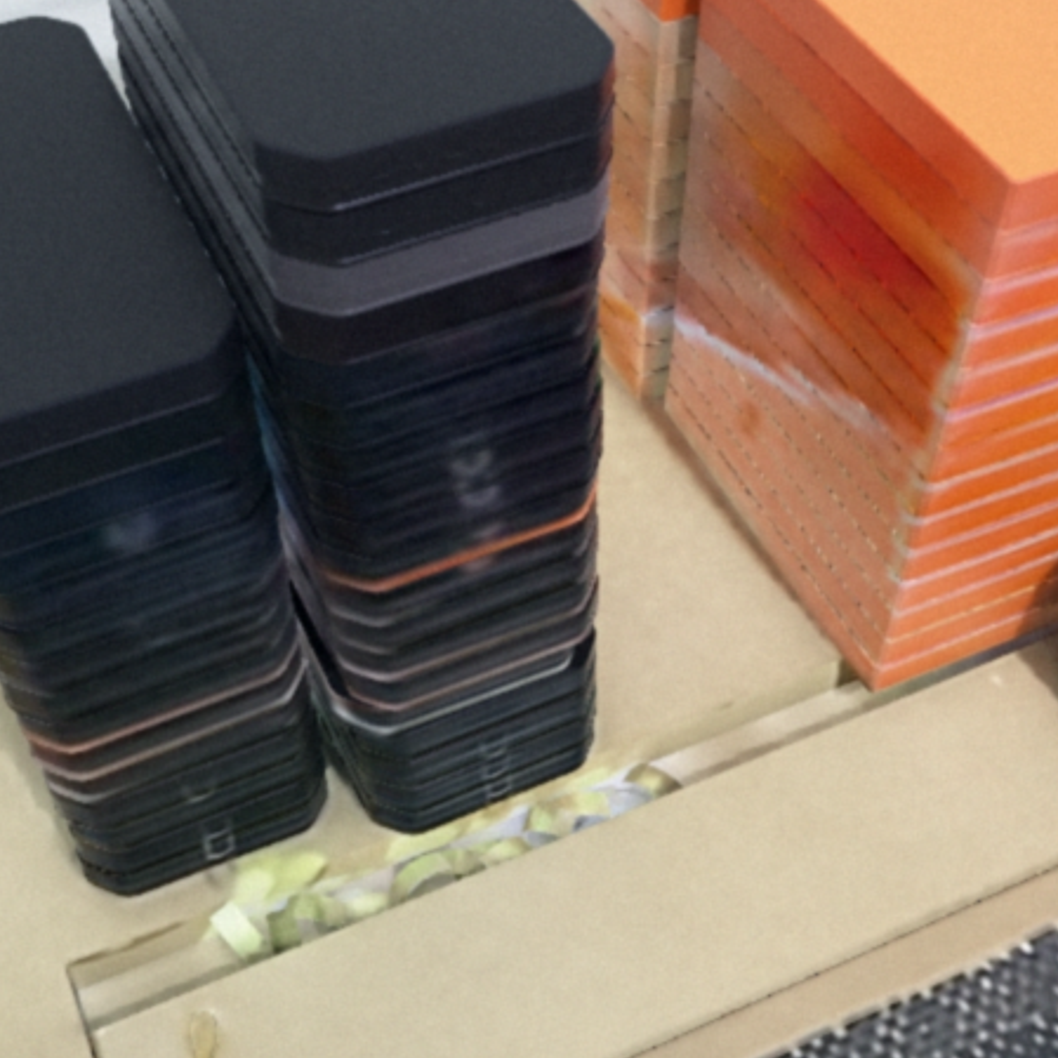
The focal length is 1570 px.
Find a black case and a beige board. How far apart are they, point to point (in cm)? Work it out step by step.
Black case: at (225, 825), depth ≈ 51.1 cm
Beige board: at (359, 1009), depth ≈ 49.3 cm
Gap in the image plane ≈ 7.1 cm
Depth gap = 51.1 - 49.3 = 1.8 cm
Straight-line distance = sqrt(gap in the image plane^2 + depth gap^2) = sqrt(7.1^2 + 1.8^2) = 7.3 cm
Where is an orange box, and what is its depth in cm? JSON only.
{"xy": [766, 269], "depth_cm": 53.4}
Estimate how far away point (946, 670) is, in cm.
59.6
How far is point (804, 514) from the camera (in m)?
0.569
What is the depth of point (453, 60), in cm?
34.7
